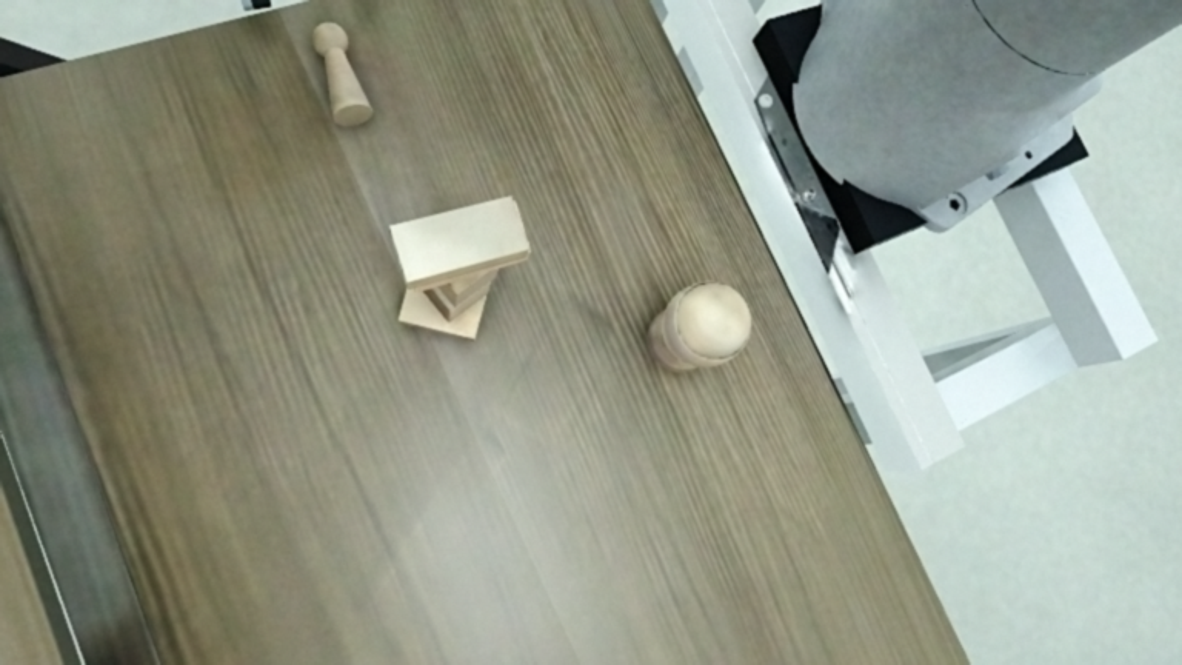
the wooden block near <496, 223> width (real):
3 cm
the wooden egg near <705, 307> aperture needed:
4 cm
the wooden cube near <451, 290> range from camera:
37 cm
